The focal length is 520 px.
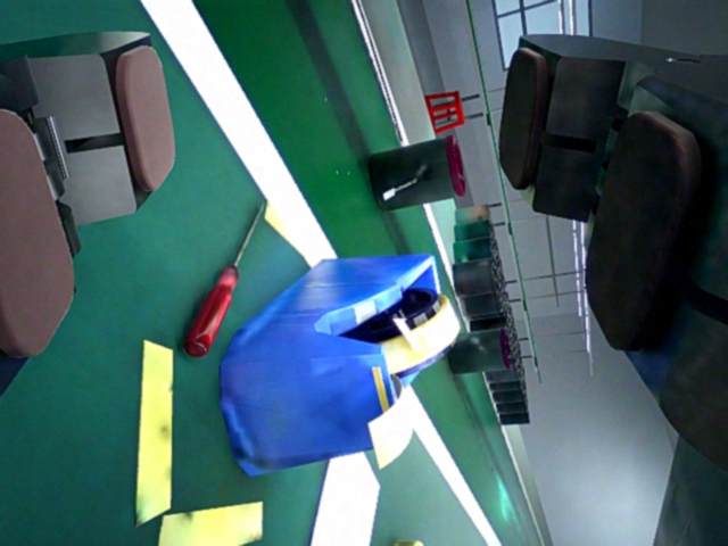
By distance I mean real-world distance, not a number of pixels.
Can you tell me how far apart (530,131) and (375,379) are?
0.174 metres

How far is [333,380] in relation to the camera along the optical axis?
265mm

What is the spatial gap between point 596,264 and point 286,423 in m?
0.220

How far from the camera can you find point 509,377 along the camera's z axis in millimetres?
1409

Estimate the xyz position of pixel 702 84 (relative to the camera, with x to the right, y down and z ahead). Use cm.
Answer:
(4.4, -2.5, 6.8)

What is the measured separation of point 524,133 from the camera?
0.383 ft

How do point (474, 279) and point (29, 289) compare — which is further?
point (474, 279)

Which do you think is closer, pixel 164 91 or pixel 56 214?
pixel 56 214

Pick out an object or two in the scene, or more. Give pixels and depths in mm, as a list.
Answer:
- red screwdriver [225,282]: 279 mm
- blue tape dispenser [270,382]: 268 mm
- dark cylinder [464,272]: 1137 mm

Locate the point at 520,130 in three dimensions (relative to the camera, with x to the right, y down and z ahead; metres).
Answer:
(0.036, -0.033, 0.121)

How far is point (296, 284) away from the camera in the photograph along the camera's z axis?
37.0 cm

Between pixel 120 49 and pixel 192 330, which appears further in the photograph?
pixel 192 330

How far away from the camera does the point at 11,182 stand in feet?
0.215

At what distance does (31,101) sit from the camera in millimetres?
88

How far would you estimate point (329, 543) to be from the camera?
0.361 meters

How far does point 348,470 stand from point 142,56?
36.2cm

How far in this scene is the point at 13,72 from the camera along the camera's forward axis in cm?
8.3

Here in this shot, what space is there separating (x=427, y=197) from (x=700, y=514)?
1.549 meters
